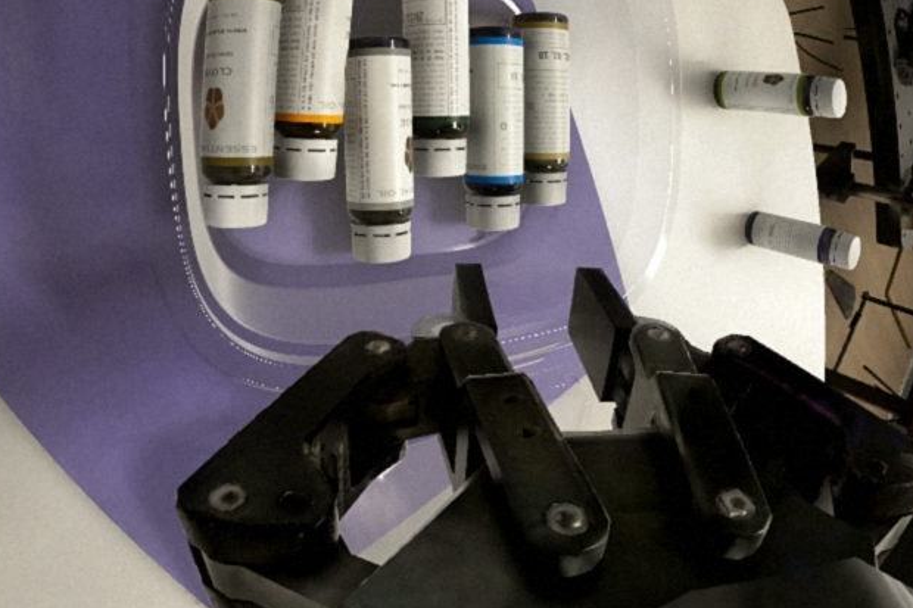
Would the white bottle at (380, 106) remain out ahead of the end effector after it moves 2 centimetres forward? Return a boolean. true
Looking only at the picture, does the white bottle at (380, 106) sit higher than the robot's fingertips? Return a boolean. True.
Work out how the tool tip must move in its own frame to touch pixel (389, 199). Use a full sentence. The end effector reaches pixel (389, 199) with its fingertips after moving 4.0 centimetres to the left, 1.7 centimetres up and 4.2 centimetres forward.
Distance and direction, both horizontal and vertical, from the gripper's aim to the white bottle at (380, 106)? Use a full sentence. Pointing the fingers straight at the white bottle at (380, 106) calls for a shift of 4.3 centimetres to the left and 4.8 centimetres up.
